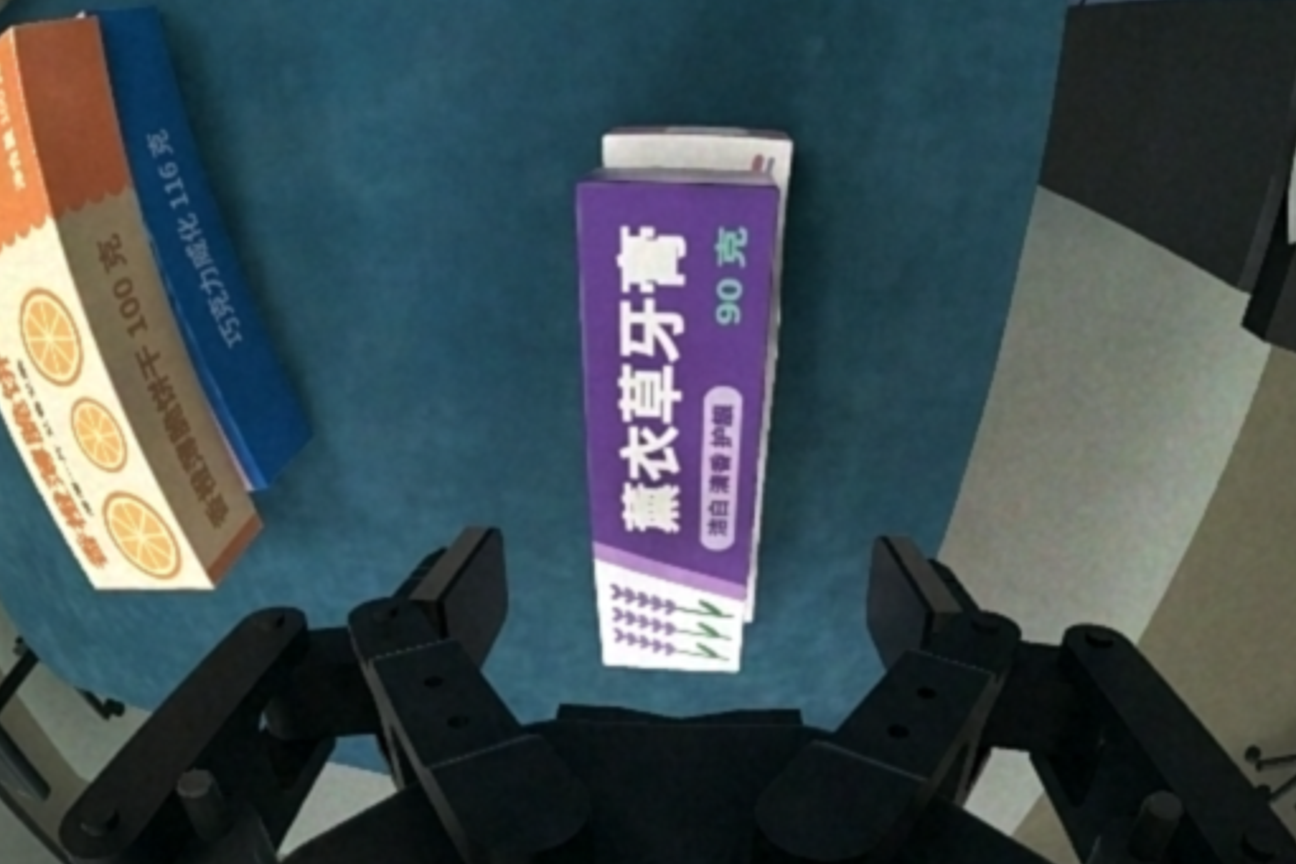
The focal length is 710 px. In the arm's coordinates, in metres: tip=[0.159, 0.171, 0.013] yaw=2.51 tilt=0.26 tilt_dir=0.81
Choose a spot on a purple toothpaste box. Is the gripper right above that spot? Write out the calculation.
Purple toothpaste box: pixel (664, 585)
Spot straight below the gripper: (700, 411)
Error right in the picture ≈ -0.011 m
Error up in the picture ≈ -0.069 m
Picture right, in the arm's axes = (cos(yaw), sin(yaw)) = (cos(2.51), sin(2.51)) = (-0.807, 0.590)
Picture up, in the arm's axes = (-sin(yaw), cos(yaw)) = (-0.590, -0.807)
Move = error right * picture right + error up * picture up = -0.011 * (-0.807, 0.590) + (-0.069) * (-0.590, -0.807) = (0.050, 0.049) m
Goal = tip + move = (0.159, 0.171) + (0.050, 0.049) = (0.209, 0.220) m
Distance to move = sqrt(0.050^2 + 0.049^2) = 0.070 m
Lined up (within 0.02 m)? 0.070 >= 0.02, so no
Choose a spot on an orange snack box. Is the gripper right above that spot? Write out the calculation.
Orange snack box: pixel (113, 471)
Spot straight below the gripper: (700, 411)
Error right in the picture ≈ -0.222 m
Error up in the picture ≈ -0.016 m
Picture right, in the arm's axes = (cos(yaw), sin(yaw)) = (cos(2.51), sin(2.51)) = (-0.807, 0.590)
Picture up, in the arm's axes = (-sin(yaw), cos(yaw)) = (-0.590, -0.807)
Move = error right * picture right + error up * picture up = -0.222 * (-0.807, 0.590) + (-0.016) * (-0.590, -0.807) = (0.189, -0.118) m
Goal = tip + move = (0.159, 0.171) + (0.189, -0.118) = (0.348, 0.053) m
Distance to move = sqrt(0.189^2 + (-0.118)^2) = 0.223 m
Lined up (within 0.02 m)? 0.223 >= 0.02, so no
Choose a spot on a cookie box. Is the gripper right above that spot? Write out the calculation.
Cookie box: pixel (222, 306)
Spot straight below the gripper: (700, 411)
Error right in the picture ≈ -0.199 m
Error up in the picture ≈ 0.023 m
Picture right, in the arm's axes = (cos(yaw), sin(yaw)) = (cos(2.51), sin(2.51)) = (-0.807, 0.590)
Picture up, in the arm's axes = (-sin(yaw), cos(yaw)) = (-0.590, -0.807)
Move = error right * picture right + error up * picture up = -0.199 * (-0.807, 0.590) + 0.023 * (-0.590, -0.807) = (0.147, -0.136) m
Goal = tip + move = (0.159, 0.171) + (0.147, -0.136) = (0.306, 0.035) m
Distance to move = sqrt(0.147^2 + (-0.136)^2) = 0.200 m
Lined up (within 0.02 m)? 0.200 >= 0.02, so no
